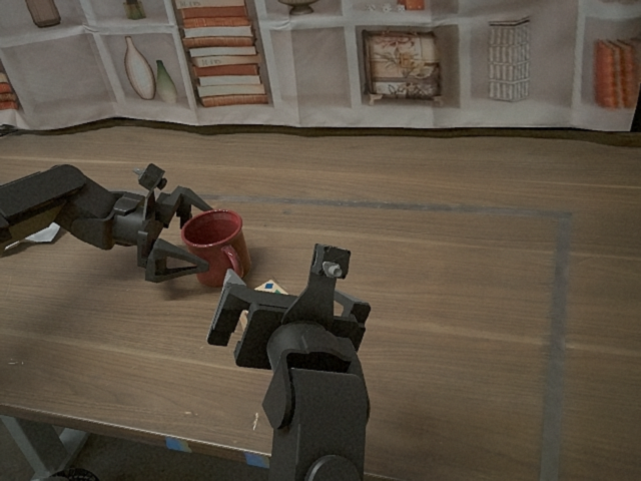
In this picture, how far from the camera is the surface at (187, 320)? That's 954 millimeters.
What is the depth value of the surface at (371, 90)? Roughly 1233 millimeters from the viewpoint.
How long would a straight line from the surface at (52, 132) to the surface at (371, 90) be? Close to 714 millimeters.
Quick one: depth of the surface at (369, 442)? That's 753 millimeters.
